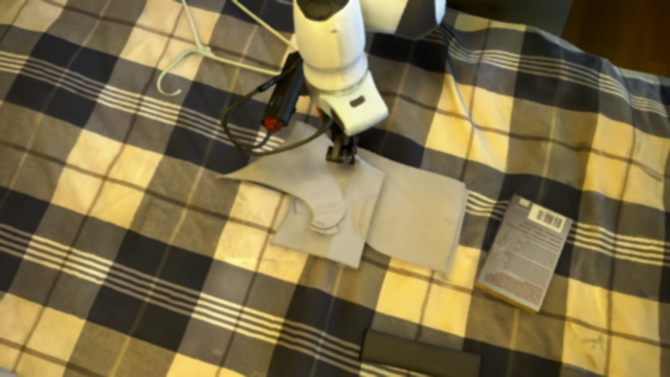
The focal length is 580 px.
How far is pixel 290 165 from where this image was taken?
97.9cm

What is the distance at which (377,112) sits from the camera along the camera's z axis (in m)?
0.774

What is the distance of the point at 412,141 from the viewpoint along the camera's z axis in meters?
1.058

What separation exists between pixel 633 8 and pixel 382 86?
4.177 feet

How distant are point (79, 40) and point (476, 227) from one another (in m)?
0.832

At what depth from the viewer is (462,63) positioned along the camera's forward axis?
1118mm

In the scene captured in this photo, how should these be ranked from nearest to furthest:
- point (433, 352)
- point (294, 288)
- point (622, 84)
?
point (433, 352), point (294, 288), point (622, 84)

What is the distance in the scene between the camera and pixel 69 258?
97.8 centimetres

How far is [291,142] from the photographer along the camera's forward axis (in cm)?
99.8

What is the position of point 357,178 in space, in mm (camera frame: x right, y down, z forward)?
(38, -17, 990)

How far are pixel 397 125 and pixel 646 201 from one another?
0.452m

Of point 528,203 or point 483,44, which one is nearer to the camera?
point 528,203

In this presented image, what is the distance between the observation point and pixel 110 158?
105.8cm

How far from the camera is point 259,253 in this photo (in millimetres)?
997

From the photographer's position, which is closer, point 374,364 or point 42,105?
point 374,364

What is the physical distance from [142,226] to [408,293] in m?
0.466

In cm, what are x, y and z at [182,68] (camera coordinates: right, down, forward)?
(-29.2, -23.0, 111.8)
